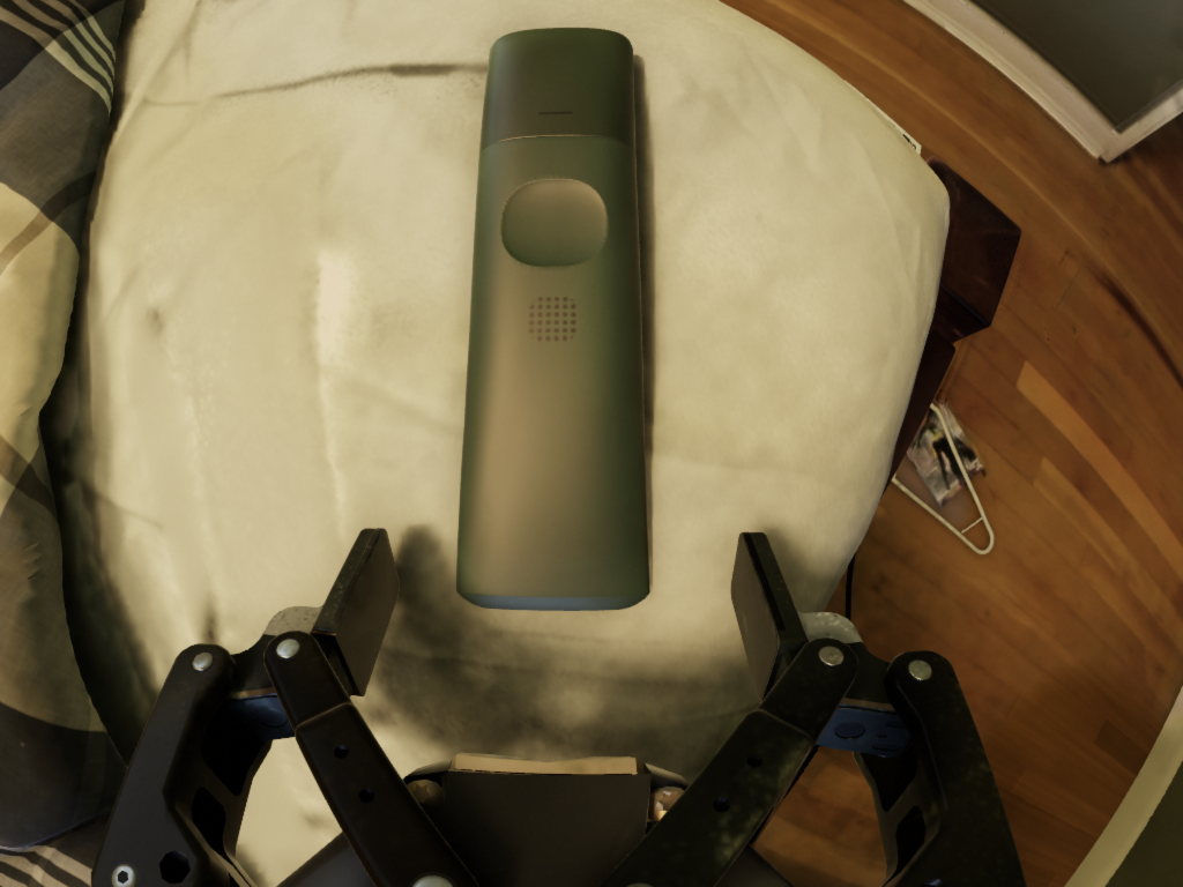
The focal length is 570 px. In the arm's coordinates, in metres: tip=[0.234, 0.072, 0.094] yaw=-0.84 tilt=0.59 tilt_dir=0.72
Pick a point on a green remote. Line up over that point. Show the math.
Green remote: at (537, 416)
Going straight down, the gripper lands at: (565, 531)
Error right in the image ≈ -0.006 m
Error up in the image ≈ 0.029 m
Image right, in the arm's axes = (cos(yaw), sin(yaw)) = (cos(-0.84), sin(-0.84)) = (0.667, -0.745)
Image up, in the arm's axes = (-sin(yaw), cos(yaw)) = (0.745, 0.667)
Move = error right × image right + error up × image up = -0.006 × (0.667, -0.745) + 0.029 × (0.745, 0.667) = (0.018, 0.024) m
New position = tip + move = (0.234, 0.072) + (0.018, 0.024) = (0.252, 0.096) m
Length of the move = √(0.018² + 0.024²) = 0.030 m
Lined up already (within 0.02 m)? 0.030 ≥ 0.02, so no
